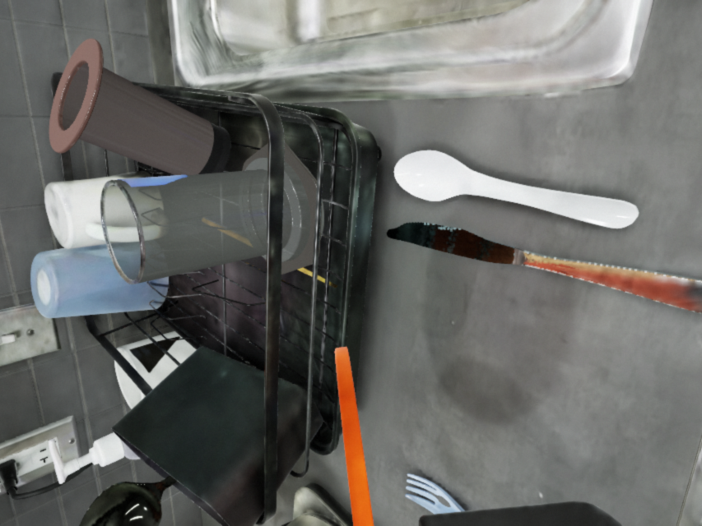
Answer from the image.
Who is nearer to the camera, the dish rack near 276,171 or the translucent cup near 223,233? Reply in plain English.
The dish rack is in front.
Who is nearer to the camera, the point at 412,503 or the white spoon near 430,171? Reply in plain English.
The white spoon near 430,171 is in front.
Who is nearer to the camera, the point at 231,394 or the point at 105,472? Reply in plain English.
The point at 231,394 is in front.
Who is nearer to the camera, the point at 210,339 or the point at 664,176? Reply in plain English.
The point at 664,176 is in front.
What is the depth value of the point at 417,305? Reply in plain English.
Close to 35.2 centimetres.
